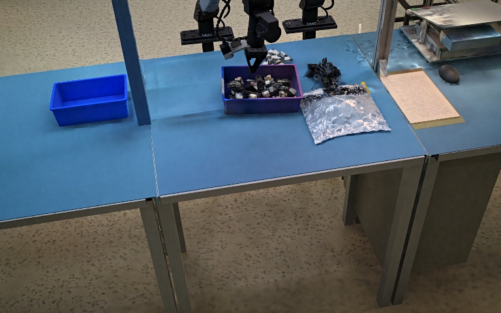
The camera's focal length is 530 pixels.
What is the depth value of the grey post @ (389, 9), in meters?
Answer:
1.73 metres
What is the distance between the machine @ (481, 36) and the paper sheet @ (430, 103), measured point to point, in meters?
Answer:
0.33 metres
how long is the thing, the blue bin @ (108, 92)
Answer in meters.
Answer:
0.24 metres
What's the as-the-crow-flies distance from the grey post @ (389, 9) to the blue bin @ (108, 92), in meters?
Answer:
0.97 metres
